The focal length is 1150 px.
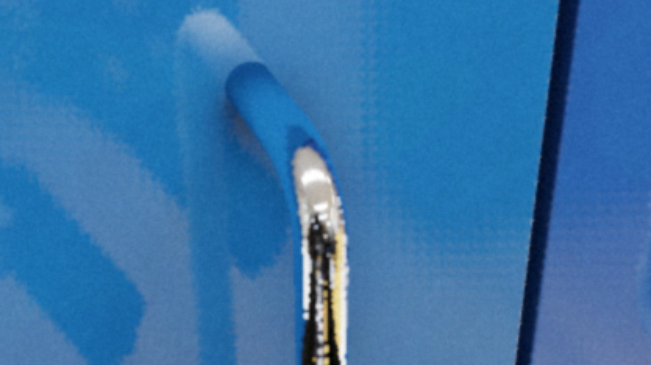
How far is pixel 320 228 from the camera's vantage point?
14.6 cm

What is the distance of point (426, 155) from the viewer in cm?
18.6

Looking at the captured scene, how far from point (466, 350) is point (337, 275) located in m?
0.072

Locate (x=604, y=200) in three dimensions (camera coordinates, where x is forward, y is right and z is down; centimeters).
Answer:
(20.9, 5.1, 0.3)

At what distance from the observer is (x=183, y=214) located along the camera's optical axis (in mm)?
173

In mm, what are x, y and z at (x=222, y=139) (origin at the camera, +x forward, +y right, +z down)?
(168, -15, -6)

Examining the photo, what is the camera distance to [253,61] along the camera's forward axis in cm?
16.4

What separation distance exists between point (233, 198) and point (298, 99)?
0.019 m

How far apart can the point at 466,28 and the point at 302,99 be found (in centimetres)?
2.8

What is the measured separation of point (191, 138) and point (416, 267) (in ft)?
0.171

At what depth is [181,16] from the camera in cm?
15.5

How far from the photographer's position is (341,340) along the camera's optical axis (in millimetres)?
157

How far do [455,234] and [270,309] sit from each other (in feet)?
0.114

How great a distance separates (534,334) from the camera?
222 mm

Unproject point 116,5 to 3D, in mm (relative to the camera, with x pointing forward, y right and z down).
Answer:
(151, -27, -23)

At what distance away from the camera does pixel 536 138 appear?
19.4cm

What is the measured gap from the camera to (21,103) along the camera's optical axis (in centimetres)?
15.3
